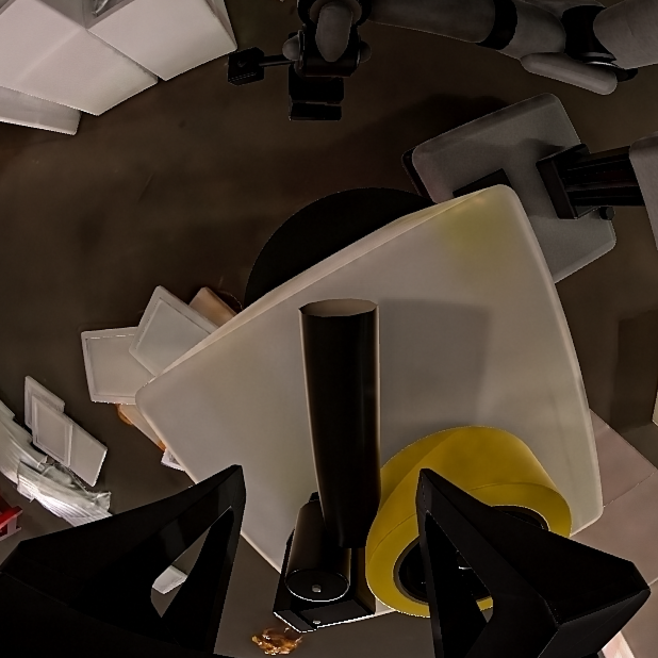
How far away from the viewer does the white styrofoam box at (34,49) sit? 0.428 m
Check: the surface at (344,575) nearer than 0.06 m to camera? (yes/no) no
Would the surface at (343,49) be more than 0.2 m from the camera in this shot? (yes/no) yes
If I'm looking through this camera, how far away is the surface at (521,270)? 0.153 m
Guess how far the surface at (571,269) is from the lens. 0.797 m
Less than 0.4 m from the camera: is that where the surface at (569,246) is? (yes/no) no
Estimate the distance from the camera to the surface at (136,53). 0.655 m
